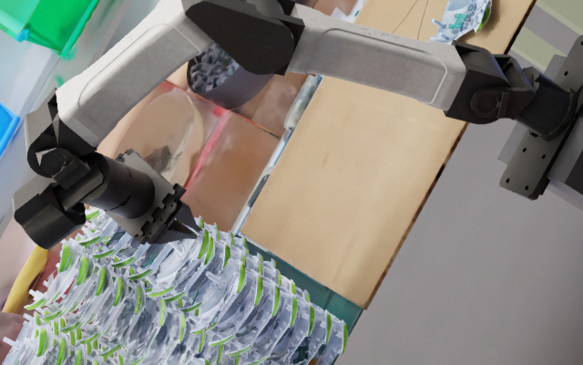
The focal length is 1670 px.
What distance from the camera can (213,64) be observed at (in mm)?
2488

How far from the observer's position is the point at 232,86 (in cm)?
241.3

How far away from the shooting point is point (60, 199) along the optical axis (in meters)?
1.817

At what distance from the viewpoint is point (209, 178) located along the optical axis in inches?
93.82

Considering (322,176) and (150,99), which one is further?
(150,99)

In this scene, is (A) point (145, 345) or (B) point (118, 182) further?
(A) point (145, 345)

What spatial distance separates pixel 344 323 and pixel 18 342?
0.482 meters

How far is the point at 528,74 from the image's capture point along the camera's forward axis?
73.22 inches

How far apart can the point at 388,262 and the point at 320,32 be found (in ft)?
1.270

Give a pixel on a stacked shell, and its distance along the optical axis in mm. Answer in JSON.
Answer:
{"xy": [105, 279], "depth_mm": 2061}

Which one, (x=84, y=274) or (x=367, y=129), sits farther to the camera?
(x=367, y=129)

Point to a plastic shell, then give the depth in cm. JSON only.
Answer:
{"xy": [215, 306], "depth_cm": 203.1}

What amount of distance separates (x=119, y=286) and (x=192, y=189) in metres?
0.345

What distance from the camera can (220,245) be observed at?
6.897ft

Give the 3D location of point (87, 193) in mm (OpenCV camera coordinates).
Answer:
(-220, 12, 1807)

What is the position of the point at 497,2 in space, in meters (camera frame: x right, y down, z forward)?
(0.259, -0.226, 2.098)

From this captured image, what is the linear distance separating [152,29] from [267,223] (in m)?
0.641

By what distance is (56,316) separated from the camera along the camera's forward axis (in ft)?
6.802

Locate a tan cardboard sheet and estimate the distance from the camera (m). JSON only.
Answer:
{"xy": [372, 156], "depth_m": 2.174}

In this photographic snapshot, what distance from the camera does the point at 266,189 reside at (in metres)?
2.369
